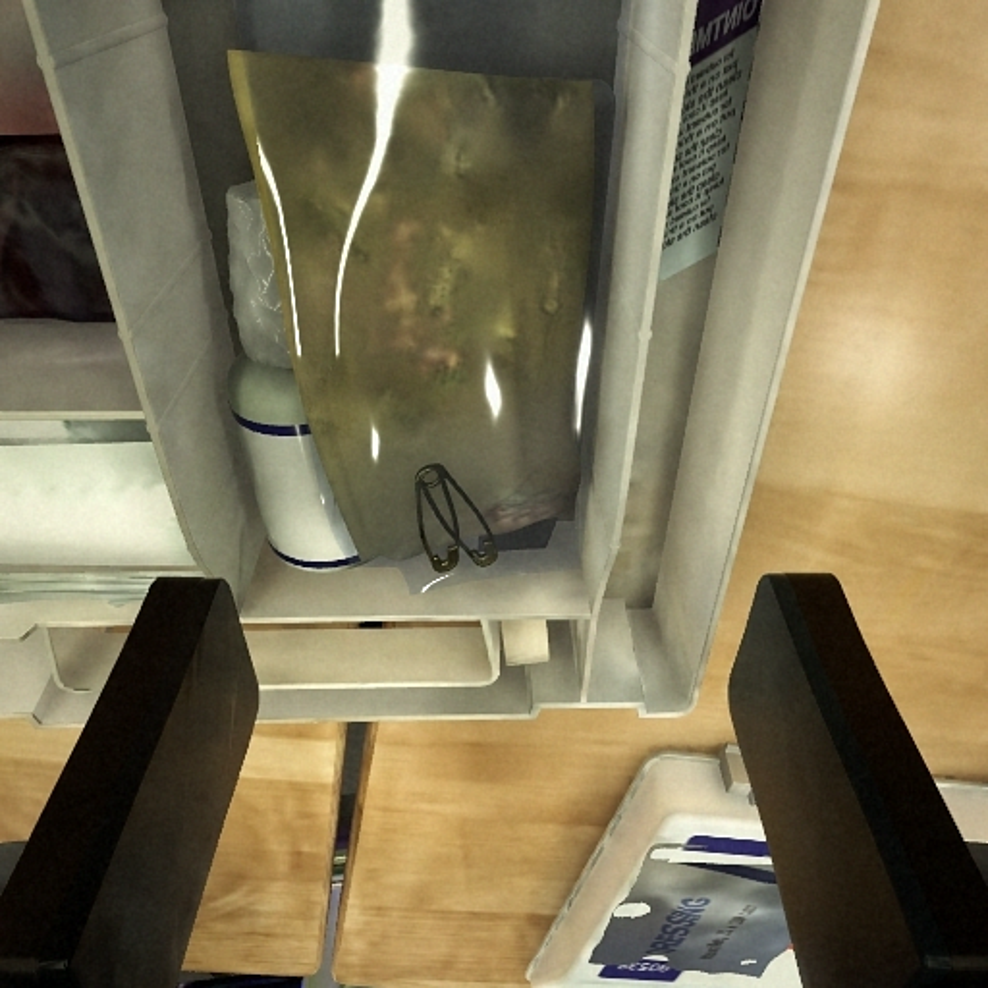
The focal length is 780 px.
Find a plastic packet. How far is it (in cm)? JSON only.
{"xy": [413, 186], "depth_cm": 13.9}
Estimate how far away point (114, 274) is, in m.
0.127
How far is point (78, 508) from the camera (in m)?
0.193
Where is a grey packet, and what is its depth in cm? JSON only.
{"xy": [751, 925], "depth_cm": 32.2}
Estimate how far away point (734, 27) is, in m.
0.151
